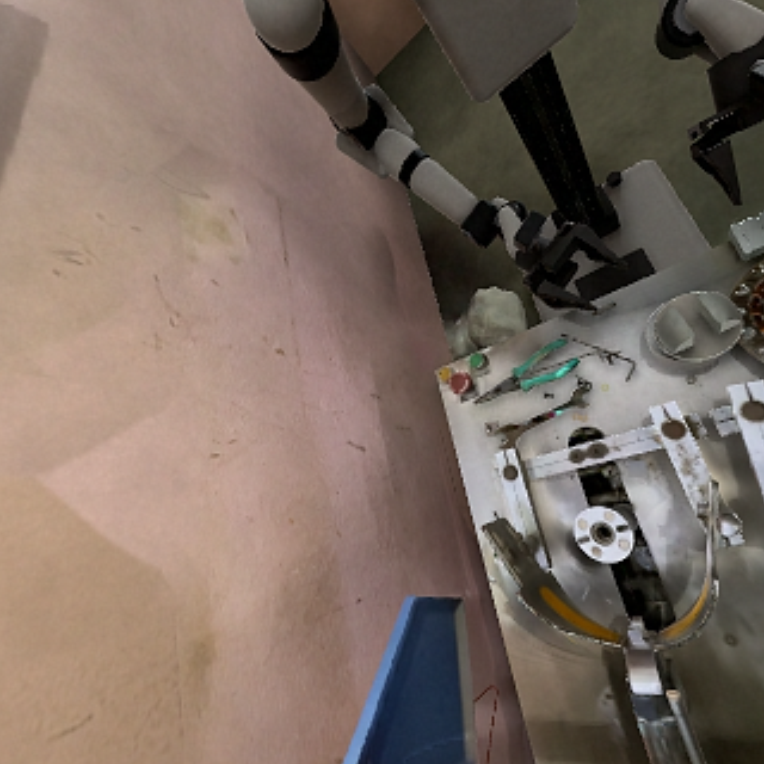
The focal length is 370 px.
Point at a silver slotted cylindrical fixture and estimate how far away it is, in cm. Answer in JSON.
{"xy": [698, 328], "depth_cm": 42.4}
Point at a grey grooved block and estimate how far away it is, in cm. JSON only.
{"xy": [741, 235], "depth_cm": 44.5}
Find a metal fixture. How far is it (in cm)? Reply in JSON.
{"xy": [674, 435], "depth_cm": 41.7}
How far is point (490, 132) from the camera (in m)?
1.765
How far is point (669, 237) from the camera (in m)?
1.049
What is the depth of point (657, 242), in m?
1.065
